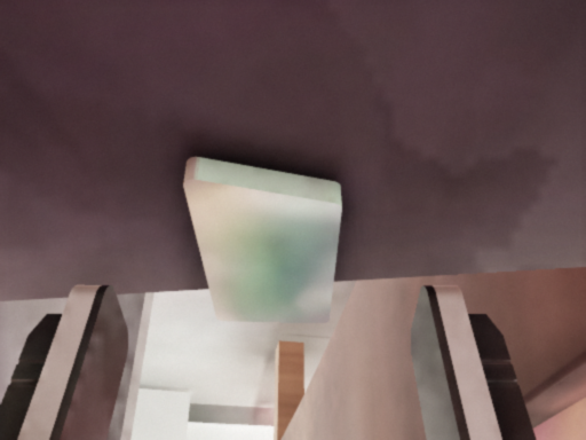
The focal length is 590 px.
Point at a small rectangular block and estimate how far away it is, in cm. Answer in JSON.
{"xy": [246, 250], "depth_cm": 12.7}
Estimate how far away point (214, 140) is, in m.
0.11
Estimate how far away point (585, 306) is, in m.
0.21
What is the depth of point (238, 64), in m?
0.10
